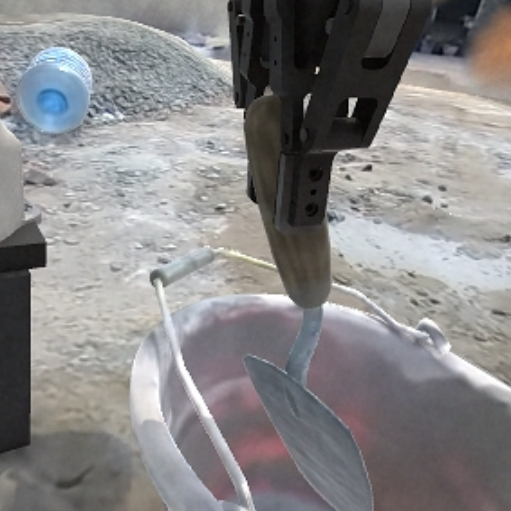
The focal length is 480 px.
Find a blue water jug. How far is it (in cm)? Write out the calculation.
Pixel: (65, 82)
Endpoints: (16, 90), (92, 90)
Span in pixels = 92 − 16 = 76 px
True span ≈ 26.8 cm
Depth = focal length × true span ÷ span in pixels = 480 × 26.8 ÷ 76 = 169.3 cm
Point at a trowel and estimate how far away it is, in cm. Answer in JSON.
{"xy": [329, 443], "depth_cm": 26.7}
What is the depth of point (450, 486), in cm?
37.1
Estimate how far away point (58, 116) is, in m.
1.796
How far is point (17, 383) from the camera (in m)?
0.448
